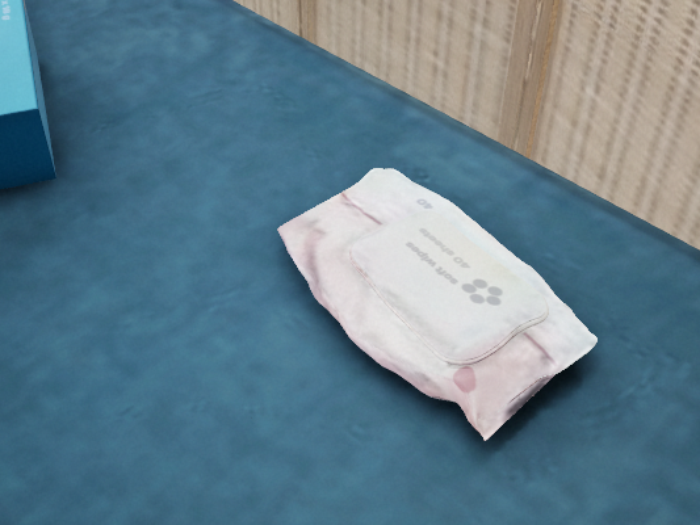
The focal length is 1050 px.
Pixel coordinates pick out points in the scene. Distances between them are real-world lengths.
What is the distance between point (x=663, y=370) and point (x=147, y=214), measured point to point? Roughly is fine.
30 centimeters
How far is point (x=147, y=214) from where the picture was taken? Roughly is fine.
61 centimeters
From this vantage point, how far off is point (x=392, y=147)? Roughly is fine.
66 centimeters
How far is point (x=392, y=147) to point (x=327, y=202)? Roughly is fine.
8 centimeters
